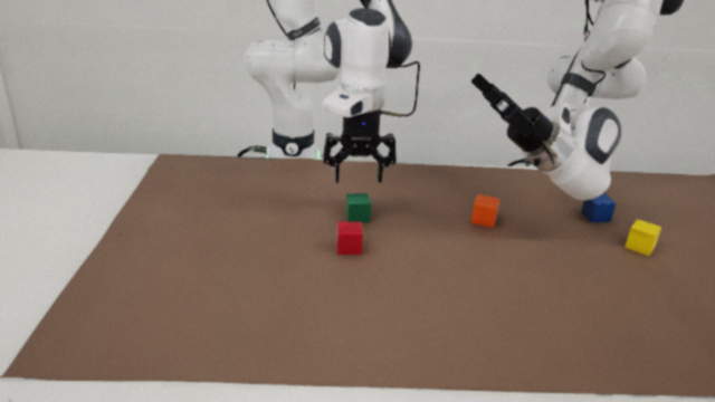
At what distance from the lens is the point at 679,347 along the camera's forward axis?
953mm

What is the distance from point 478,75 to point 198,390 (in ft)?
2.396

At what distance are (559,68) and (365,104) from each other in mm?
703

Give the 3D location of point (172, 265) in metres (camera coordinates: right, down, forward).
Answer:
(-0.346, 0.120, 1.096)

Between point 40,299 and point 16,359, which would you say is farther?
point 40,299

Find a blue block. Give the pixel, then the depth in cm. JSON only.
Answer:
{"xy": [598, 213], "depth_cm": 130.0}

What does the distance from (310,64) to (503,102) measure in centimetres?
64.2

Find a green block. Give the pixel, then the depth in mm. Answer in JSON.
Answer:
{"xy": [360, 212], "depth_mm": 1255}

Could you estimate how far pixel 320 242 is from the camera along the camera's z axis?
3.905 ft

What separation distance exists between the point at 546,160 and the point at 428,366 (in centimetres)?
46.8

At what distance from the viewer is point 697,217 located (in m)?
1.356

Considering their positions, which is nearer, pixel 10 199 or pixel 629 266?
pixel 629 266

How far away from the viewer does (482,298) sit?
1.048 meters

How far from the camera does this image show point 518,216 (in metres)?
1.331

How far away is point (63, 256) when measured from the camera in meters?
1.107

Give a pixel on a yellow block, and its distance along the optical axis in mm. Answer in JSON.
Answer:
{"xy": [646, 231], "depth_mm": 1190}

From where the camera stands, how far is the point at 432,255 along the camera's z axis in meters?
1.168

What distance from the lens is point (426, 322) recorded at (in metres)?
0.983

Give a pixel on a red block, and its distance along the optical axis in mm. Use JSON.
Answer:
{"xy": [350, 232], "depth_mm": 1134}

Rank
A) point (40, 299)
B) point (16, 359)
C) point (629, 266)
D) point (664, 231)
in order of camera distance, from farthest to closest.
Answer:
point (664, 231), point (629, 266), point (40, 299), point (16, 359)

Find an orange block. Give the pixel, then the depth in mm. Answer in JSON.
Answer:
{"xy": [484, 213], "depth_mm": 1268}

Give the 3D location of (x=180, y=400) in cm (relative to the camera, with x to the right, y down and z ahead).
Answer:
(-24.5, 27.6, 81.0)
